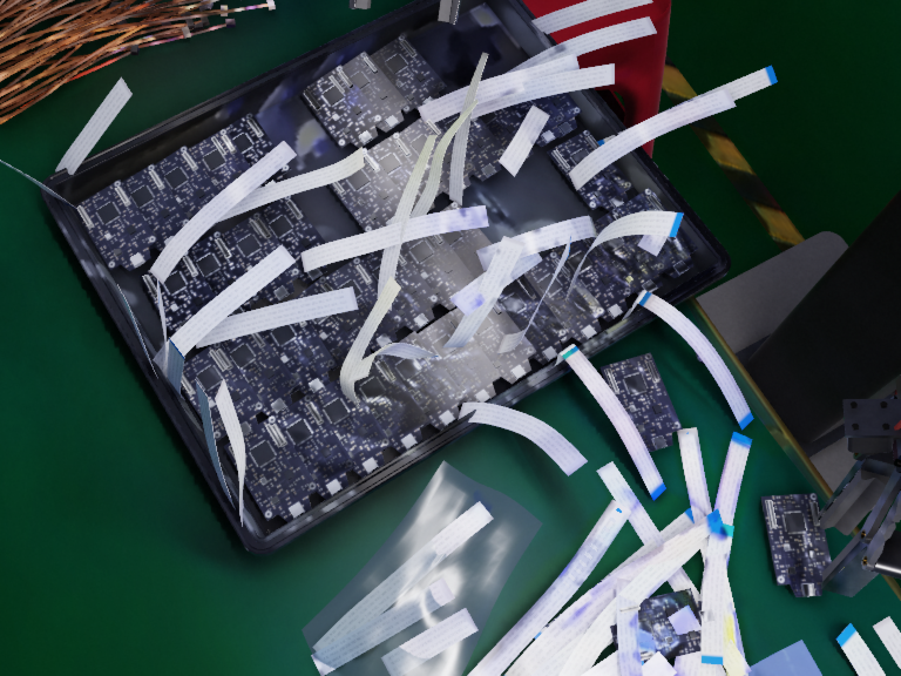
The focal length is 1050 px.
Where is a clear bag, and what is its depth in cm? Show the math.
Location: (442, 587)
Edge pixels: (376, 552), (478, 638)
Size in the image = √((478 − 376)² + (638 − 552)²) = 133 px
Physical size ≈ 9.0 cm
Depth = focal length × physical size ÷ size in the image = 1050 × 9.0 ÷ 133 = 71.1 cm
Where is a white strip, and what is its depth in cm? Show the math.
Location: (718, 572)
Edge pixels: (711, 664), (715, 555)
Size in the image = √((715 − 711)² + (664 − 555)²) = 109 px
Physical size ≈ 7.4 cm
Depth = focal length × physical size ÷ size in the image = 1050 × 7.4 ÷ 109 = 71.3 cm
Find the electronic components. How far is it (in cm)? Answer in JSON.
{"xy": [521, 289], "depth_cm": 78.9}
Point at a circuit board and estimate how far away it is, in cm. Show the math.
Location: (784, 515)
Edge pixels: (789, 495), (808, 596)
Size in the image = √((808 − 789)² + (596 − 495)²) = 103 px
Physical size ≈ 7.0 cm
Depth = focal length × physical size ÷ size in the image = 1050 × 7.0 ÷ 103 = 71.4 cm
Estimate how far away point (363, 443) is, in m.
0.73
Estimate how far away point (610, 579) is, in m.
0.72
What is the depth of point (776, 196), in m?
1.85
